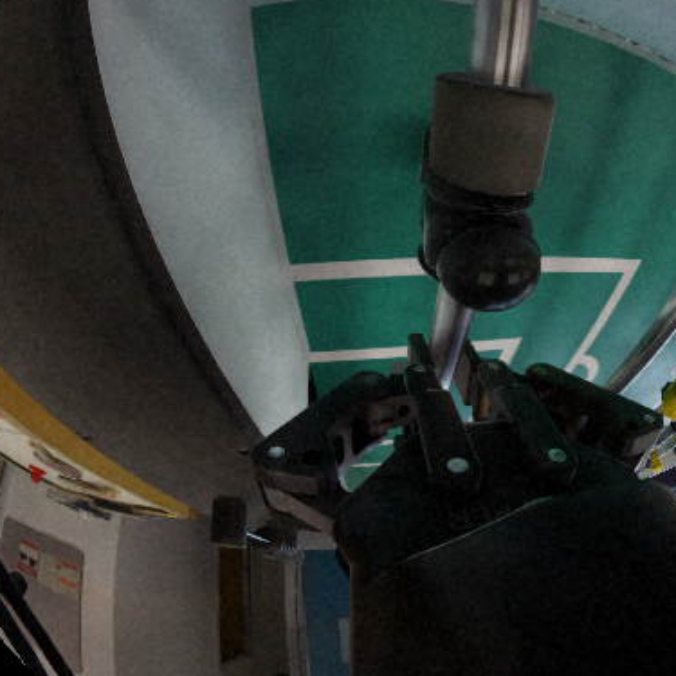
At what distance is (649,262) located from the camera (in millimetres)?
189

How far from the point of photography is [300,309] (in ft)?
0.766

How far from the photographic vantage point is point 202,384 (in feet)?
0.321

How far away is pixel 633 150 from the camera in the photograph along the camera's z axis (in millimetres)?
125

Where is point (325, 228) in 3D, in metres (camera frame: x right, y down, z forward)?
(-0.008, -0.061, 0.184)

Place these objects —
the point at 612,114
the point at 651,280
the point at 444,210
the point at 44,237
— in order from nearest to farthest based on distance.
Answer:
the point at 44,237 < the point at 444,210 < the point at 612,114 < the point at 651,280

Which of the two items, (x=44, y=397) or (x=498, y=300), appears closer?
(x=498, y=300)

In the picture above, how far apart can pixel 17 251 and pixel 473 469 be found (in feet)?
0.401

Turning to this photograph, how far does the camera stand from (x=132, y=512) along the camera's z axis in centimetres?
93.4

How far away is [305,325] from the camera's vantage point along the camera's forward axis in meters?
0.246

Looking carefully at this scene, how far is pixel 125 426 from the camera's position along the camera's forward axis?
12.7 cm

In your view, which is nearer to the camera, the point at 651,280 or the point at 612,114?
the point at 612,114

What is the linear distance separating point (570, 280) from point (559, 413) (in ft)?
0.486

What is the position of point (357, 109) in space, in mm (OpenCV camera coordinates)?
(6, -105, 132)

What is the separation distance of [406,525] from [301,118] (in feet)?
0.531

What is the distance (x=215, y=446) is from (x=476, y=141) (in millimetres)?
144

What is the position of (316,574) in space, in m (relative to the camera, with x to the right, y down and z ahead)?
(-0.156, 1.296, 1.570)

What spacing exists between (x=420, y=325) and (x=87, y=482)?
3.468ft

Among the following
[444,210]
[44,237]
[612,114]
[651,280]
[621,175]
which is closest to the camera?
[44,237]

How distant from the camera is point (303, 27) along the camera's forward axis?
0.101 metres

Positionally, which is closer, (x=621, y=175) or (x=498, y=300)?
(x=498, y=300)

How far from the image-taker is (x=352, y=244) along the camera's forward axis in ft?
0.631
